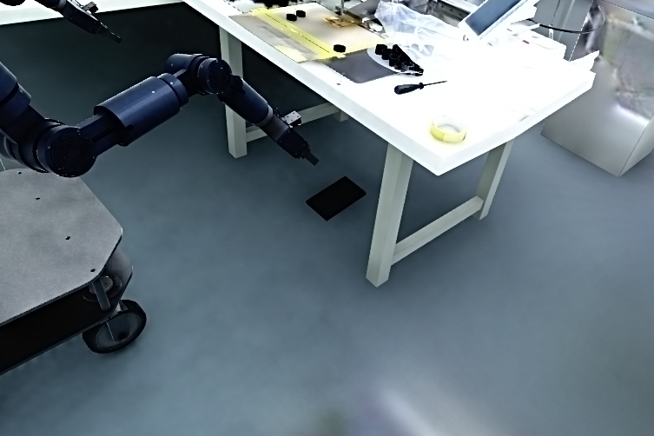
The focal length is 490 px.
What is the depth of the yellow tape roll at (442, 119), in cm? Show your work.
Actual size: about 8.5 cm
Opposite edges: (430, 125), (466, 133)
Size in the image = sqrt((466 - 430)^2 + (133 - 125)^2) = 37 px
Distance = focal length * actual size / size in the image = 490 * 8.5 / 37 = 112.6 cm
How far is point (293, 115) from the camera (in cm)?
106.4
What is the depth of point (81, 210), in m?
1.300
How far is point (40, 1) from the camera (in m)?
1.343
